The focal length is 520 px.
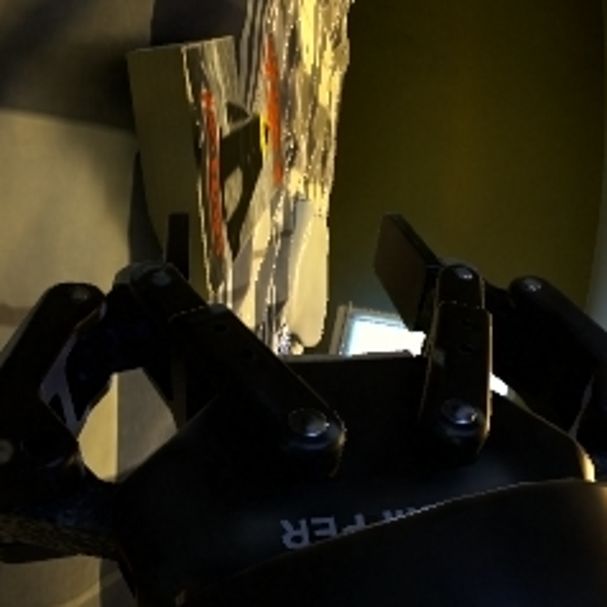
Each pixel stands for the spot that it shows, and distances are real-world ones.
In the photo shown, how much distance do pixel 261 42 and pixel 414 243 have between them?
16.5 centimetres

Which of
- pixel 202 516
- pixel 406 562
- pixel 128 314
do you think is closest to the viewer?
pixel 406 562

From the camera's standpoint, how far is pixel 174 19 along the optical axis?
19.1cm

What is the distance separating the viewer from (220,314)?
9.8cm

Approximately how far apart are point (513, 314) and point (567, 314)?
0.015 meters

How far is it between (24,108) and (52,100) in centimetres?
1.2

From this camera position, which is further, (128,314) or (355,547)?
(128,314)

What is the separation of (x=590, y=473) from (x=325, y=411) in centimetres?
5.1

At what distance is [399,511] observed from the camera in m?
0.073

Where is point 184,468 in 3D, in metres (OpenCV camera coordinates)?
(-0.017, 0.025, 0.075)

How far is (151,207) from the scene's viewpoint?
0.661 feet

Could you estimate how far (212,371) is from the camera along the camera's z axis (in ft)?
0.284

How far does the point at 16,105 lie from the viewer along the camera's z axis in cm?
15.2

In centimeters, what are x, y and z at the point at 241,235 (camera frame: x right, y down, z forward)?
(-3.1, -3.4, 26.0)

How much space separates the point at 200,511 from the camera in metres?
0.069

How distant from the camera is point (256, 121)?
27.2 cm

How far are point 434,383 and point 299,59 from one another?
60.9 cm

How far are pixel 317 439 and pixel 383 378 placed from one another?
0.028 m

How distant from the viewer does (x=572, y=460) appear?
8.3 cm

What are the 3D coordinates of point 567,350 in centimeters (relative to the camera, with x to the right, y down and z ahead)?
(6.3, 1.3, 11.4)

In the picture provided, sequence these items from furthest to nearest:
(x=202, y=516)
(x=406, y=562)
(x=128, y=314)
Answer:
(x=128, y=314), (x=202, y=516), (x=406, y=562)

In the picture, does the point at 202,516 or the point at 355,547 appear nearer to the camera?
the point at 355,547
